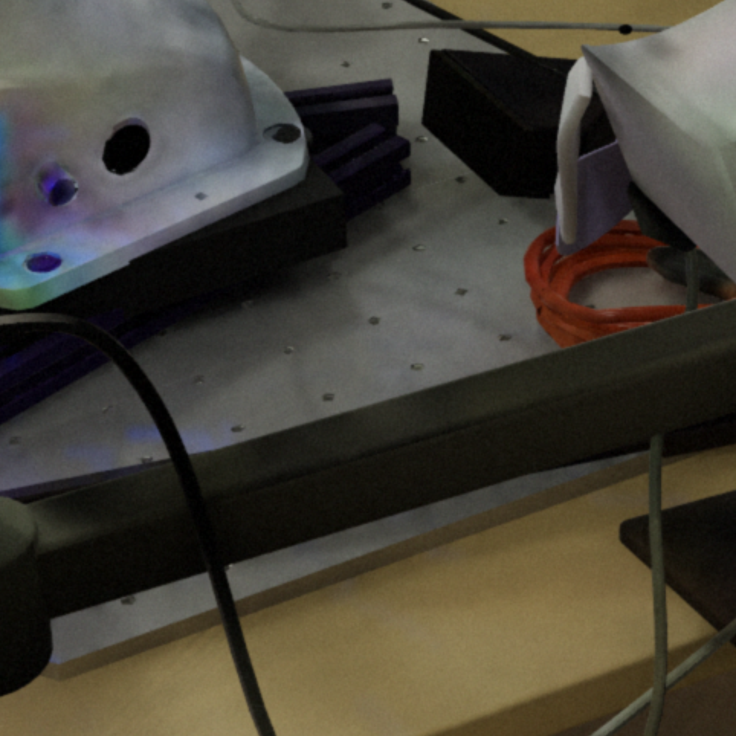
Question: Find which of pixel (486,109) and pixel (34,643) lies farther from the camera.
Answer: pixel (486,109)

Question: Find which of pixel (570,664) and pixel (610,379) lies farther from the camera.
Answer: pixel (570,664)

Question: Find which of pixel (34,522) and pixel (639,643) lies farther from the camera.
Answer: pixel (639,643)

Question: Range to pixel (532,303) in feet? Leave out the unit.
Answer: 4.7

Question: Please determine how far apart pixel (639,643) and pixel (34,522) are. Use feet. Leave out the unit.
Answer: 1.5

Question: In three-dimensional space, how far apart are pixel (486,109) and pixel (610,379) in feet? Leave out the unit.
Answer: 2.0

